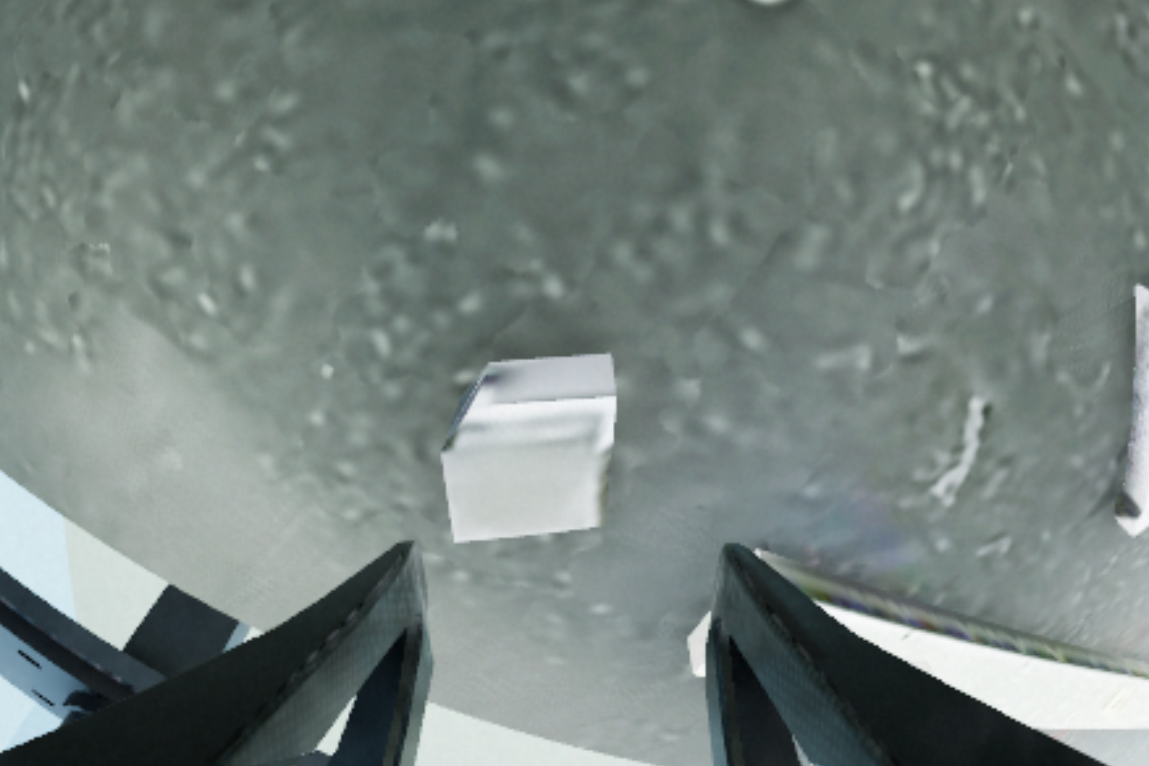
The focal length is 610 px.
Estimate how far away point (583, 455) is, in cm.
11.3
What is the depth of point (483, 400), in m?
0.113
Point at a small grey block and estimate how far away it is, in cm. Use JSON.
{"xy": [504, 470], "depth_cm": 11.6}
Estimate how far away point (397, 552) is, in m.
0.091
